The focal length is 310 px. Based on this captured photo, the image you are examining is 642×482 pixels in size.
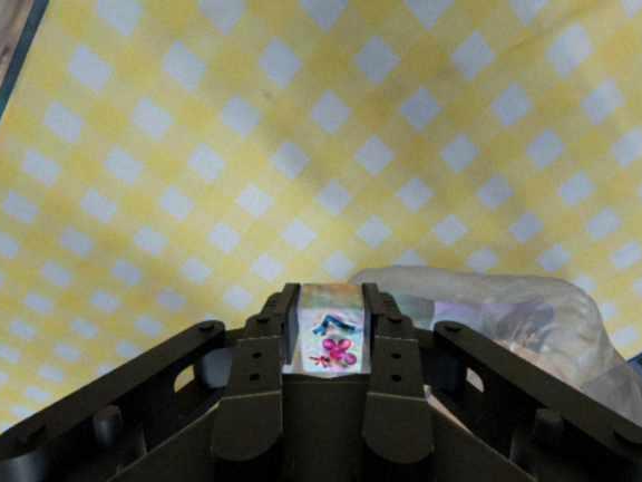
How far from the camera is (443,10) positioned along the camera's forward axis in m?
0.232

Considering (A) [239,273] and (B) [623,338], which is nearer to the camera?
(A) [239,273]

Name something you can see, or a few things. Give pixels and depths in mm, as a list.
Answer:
- small block (333, 312): 140 mm

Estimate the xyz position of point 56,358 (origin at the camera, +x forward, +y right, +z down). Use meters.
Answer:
(0.411, -0.339, 0.151)

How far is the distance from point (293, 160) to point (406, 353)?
23.5 centimetres

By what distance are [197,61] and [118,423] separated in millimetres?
265

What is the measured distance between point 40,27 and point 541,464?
1.253 ft

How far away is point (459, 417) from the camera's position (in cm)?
9.5

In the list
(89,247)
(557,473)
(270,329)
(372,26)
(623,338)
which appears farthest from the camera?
(623,338)

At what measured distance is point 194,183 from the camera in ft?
0.983

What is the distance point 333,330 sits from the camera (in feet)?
0.476

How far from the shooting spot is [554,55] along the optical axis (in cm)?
24.3

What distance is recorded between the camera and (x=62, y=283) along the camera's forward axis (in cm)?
35.7

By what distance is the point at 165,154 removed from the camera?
11.34 inches

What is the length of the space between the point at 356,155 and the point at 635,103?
239mm

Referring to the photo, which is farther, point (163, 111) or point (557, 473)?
point (163, 111)

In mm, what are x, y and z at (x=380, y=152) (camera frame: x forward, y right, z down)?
(281, 55, -81)

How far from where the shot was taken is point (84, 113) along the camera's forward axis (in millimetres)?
274
